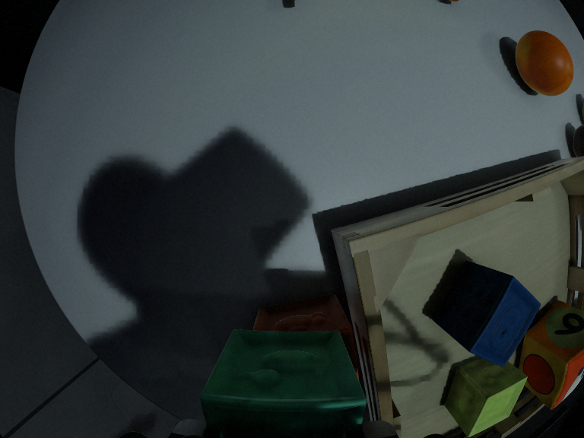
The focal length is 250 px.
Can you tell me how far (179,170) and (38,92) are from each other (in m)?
0.247

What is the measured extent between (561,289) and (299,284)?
321mm

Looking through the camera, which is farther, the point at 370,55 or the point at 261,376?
the point at 370,55

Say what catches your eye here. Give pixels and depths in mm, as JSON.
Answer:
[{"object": "lime green block", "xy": [480, 387], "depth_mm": 131}, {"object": "orange", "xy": [525, 65], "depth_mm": 132}, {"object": "blue block", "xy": [482, 297], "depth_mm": 128}]

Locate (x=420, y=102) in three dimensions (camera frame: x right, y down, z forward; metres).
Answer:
(0.099, -0.090, 0.160)

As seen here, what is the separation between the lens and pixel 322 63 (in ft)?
0.520

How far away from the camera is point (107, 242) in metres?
0.164

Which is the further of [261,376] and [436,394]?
[436,394]

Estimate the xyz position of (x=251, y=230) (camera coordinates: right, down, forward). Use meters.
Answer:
(-0.027, 0.008, 0.164)

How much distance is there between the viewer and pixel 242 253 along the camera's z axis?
165mm

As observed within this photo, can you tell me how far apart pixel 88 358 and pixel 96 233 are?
32.71 inches

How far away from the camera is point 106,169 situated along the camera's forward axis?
161 millimetres

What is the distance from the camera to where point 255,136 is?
6.35 inches

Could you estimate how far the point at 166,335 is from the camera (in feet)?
0.553

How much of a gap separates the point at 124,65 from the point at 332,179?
0.678 ft

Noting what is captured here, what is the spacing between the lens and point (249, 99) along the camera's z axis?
160 mm

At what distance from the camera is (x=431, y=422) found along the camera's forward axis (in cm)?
17.0
